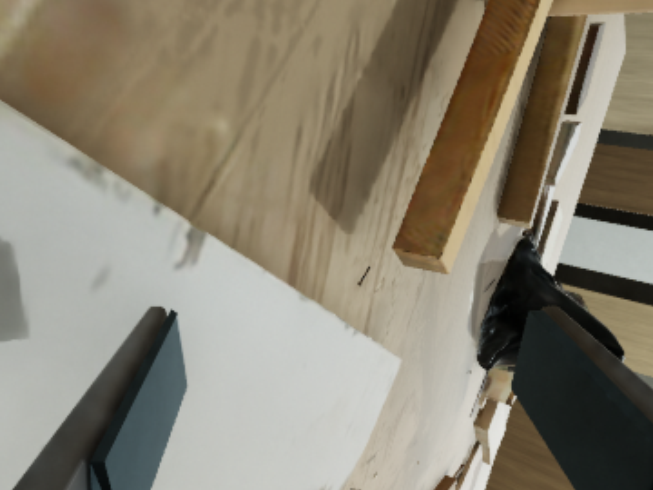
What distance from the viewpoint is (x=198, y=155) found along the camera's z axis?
0.154 m

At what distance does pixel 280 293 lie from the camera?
0.176m

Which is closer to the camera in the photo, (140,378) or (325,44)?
(140,378)

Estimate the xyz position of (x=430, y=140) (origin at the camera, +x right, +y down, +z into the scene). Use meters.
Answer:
(0.065, -0.063, 0.311)

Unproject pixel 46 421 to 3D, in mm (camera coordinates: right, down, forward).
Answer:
(-70, 45, 108)

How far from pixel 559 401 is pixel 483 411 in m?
0.728

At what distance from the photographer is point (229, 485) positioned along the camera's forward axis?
0.593 feet

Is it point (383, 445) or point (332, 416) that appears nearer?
point (332, 416)

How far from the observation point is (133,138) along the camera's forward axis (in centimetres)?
13.3

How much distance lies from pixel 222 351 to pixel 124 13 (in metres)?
0.103

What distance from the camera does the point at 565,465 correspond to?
0.286 feet

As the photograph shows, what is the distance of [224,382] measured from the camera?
0.529ft

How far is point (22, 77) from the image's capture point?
107 mm

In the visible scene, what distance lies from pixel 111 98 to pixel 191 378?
0.284ft

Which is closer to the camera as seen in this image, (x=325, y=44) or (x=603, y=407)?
(x=603, y=407)

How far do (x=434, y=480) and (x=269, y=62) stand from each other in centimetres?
60.5

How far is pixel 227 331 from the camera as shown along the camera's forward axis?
15.6cm
